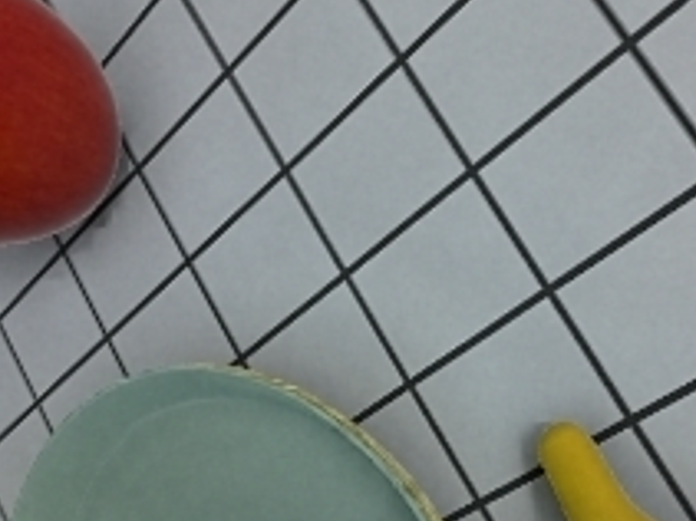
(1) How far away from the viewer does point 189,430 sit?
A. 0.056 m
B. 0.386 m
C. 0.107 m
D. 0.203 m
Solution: D.
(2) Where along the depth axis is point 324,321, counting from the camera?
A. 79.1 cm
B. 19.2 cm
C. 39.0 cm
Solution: B.
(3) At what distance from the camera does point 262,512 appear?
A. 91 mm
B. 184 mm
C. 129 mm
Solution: B.
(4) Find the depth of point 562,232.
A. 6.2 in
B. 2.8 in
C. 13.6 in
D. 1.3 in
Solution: A.
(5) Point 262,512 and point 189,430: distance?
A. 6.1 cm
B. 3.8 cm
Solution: B.
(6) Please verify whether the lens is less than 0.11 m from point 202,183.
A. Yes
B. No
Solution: B.
